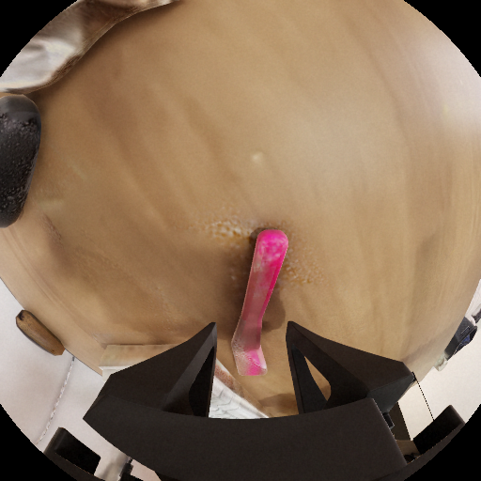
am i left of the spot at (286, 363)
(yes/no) Yes
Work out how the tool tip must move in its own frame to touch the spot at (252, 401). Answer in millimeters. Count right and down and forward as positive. 7, 145, 37
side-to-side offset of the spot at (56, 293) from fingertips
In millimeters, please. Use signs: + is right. -162
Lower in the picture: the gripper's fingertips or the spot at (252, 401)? The spot at (252, 401)
